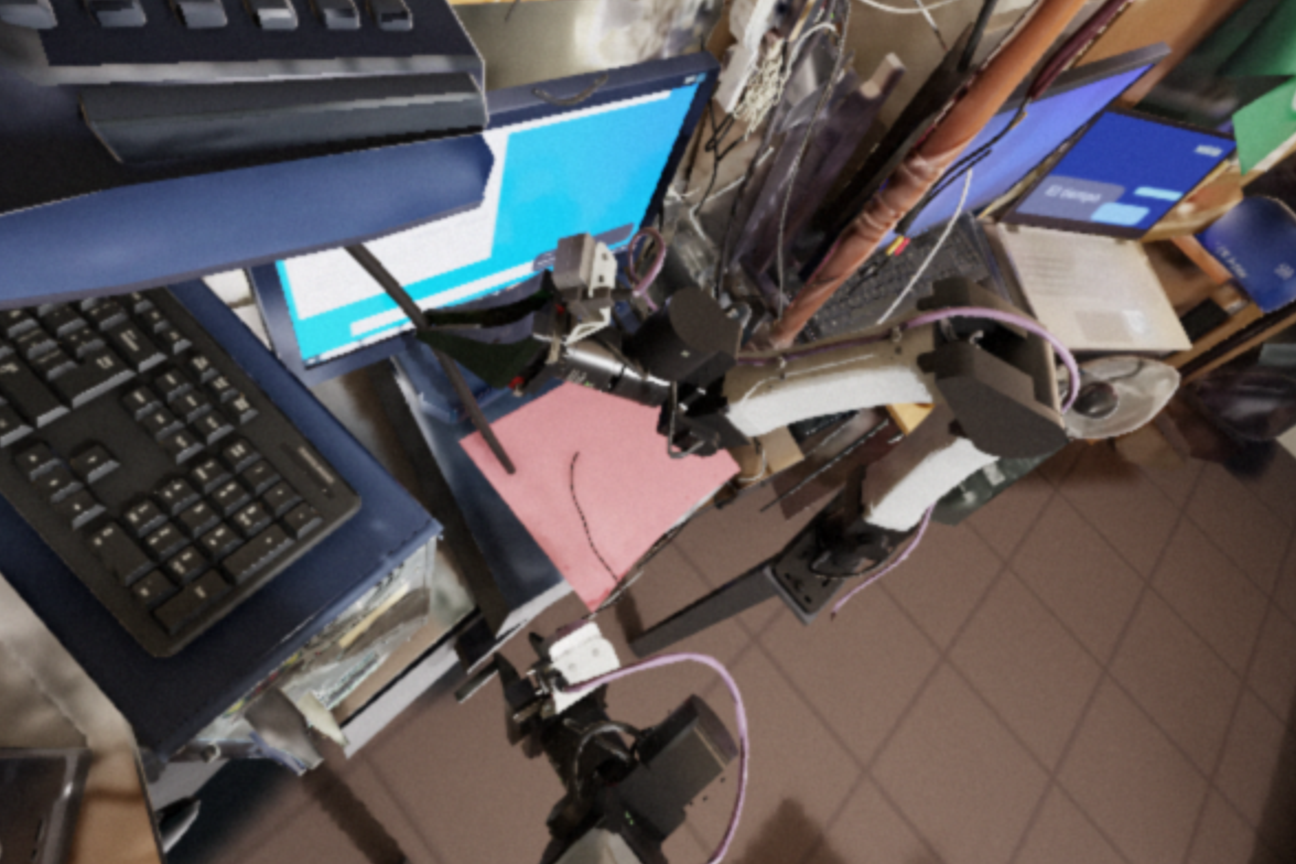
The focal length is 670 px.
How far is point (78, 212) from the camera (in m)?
0.230
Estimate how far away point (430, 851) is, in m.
1.287
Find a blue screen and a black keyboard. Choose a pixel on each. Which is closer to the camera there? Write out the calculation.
Blue screen: pixel (1134, 155), depth: about 130.6 cm
Black keyboard: pixel (47, 411), depth: about 39.2 cm
Compare the depths: 39.2 < 130.6
Answer: black keyboard
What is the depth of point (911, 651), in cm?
181.0
